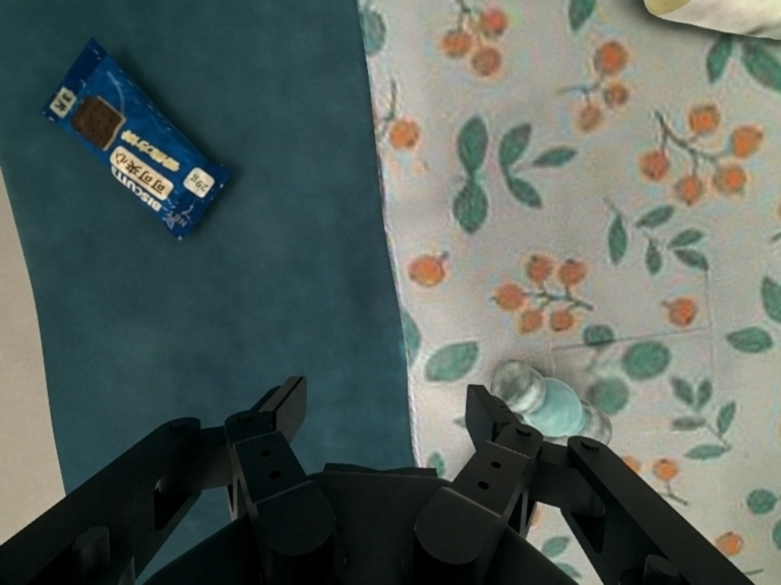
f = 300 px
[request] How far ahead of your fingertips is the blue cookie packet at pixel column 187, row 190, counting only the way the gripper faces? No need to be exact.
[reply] around 6 centimetres
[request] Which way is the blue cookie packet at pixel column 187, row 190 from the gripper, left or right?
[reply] left
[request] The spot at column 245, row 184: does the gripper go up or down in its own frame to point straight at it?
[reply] up
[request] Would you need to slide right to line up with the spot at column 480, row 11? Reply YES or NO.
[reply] YES
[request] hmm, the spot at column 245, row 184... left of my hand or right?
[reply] left
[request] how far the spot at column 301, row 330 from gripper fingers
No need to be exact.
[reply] around 10 centimetres
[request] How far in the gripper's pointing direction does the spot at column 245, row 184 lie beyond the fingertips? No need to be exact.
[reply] around 8 centimetres
